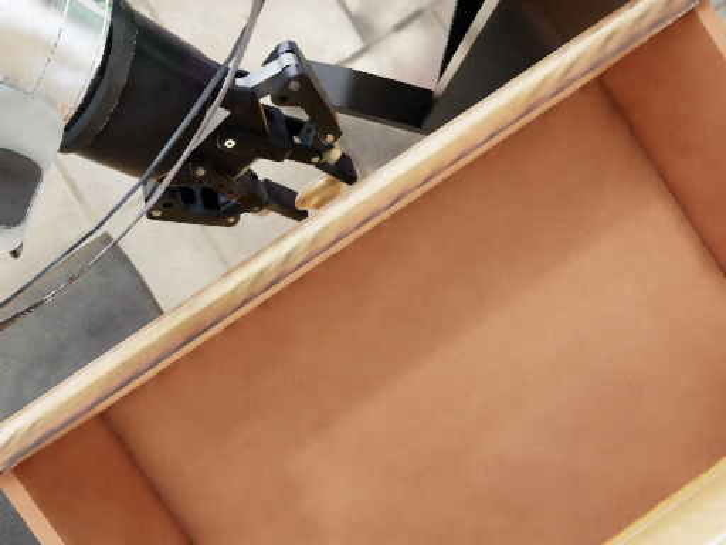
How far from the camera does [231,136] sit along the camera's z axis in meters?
0.302

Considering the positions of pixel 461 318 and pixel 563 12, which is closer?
pixel 461 318

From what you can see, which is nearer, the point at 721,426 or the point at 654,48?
the point at 654,48

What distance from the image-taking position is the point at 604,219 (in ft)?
1.534

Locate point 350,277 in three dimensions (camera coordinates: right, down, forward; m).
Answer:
(-0.010, 0.004, 0.456)

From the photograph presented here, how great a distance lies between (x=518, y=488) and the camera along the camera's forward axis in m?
0.466

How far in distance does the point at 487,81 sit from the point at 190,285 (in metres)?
0.666

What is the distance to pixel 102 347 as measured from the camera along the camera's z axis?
41.82 inches

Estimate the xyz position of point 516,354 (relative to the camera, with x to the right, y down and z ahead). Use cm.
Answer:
(12.6, 6.7, 46.5)

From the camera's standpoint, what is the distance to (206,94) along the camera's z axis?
246 millimetres

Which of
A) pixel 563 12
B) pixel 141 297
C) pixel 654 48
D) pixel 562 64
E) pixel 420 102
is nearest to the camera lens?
pixel 562 64

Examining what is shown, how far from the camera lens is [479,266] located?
1.516 ft

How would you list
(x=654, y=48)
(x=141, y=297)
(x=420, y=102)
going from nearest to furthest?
(x=654, y=48) < (x=420, y=102) < (x=141, y=297)

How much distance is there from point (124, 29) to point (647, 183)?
408 millimetres

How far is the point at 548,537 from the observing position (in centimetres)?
46.8

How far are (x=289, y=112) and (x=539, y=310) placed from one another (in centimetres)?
76.0

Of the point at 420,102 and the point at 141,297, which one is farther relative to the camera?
the point at 141,297

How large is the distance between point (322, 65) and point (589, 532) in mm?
787

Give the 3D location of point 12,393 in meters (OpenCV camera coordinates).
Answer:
(-0.654, 0.226, 1.054)

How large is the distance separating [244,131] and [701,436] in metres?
0.441

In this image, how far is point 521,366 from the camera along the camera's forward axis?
0.465 m

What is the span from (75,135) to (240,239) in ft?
2.759

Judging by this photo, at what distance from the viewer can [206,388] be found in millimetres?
451
